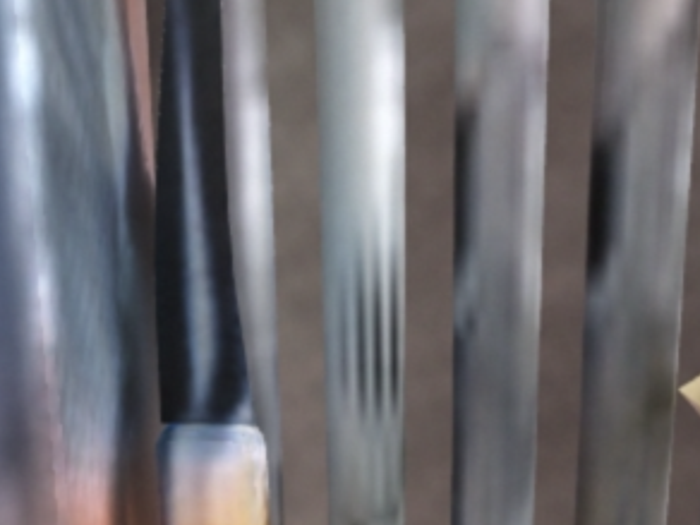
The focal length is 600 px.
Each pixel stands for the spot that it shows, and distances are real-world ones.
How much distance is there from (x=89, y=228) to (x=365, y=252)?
0.061 meters

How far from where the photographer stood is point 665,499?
0.153 metres

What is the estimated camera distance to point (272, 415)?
14.6 centimetres

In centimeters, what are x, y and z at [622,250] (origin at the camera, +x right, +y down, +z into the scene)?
(5.9, -0.2, 14.6)

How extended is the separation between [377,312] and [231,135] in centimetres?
5.3

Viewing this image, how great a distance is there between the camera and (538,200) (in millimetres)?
144

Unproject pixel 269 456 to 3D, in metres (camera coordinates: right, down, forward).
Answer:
(-0.021, 0.049, 0.146)

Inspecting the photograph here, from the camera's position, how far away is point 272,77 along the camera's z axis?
979 millimetres

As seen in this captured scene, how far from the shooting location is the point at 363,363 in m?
0.142

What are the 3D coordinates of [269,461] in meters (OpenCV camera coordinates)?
(-0.021, 0.050, 0.146)

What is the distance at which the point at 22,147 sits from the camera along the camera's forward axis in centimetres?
8.4

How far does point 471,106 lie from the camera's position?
0.142 m

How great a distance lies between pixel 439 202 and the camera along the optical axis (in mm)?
1017

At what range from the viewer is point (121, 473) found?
121 mm

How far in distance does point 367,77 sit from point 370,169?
0.064ft
